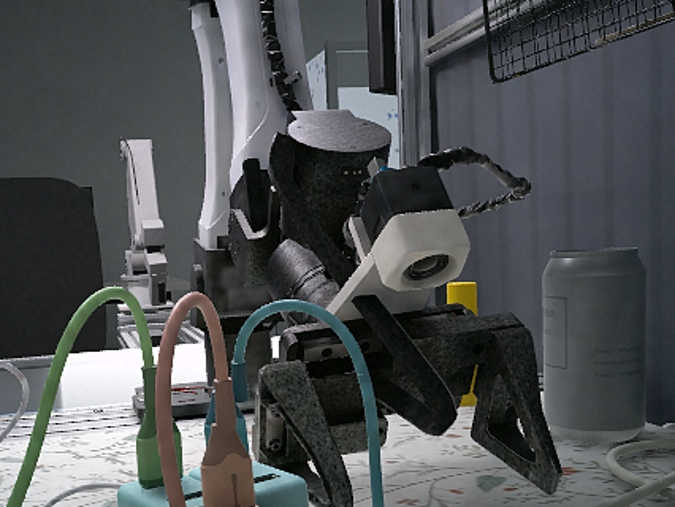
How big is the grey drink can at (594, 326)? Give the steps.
Real size ≈ 13.2 cm
Edges: (594, 249), (594, 443)
Size in the image = 443 - 249 = 194 px
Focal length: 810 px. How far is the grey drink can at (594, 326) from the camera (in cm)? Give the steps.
Distance = focal length × real size / size in the image = 810 × 13.2 / 194 = 55.1 cm
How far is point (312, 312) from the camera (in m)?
0.252
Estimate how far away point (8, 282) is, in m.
2.197
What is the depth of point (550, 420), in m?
0.577
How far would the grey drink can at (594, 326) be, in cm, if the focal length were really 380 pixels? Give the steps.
Distance = focal length × real size / size in the image = 380 × 13.2 / 194 = 25.9 cm
